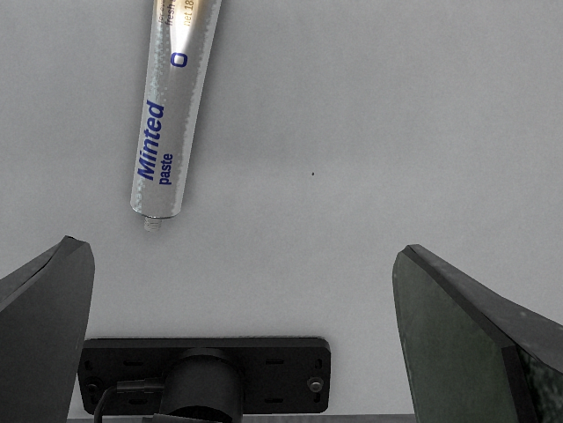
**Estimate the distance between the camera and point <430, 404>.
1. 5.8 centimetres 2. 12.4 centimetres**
2

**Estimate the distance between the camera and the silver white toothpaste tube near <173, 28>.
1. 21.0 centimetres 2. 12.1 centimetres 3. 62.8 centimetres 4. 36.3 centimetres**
4

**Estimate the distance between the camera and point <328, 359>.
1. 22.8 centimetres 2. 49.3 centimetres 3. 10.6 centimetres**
2

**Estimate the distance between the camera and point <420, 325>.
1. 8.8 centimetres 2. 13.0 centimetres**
2

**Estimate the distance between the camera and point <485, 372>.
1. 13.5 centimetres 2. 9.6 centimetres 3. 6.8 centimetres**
2

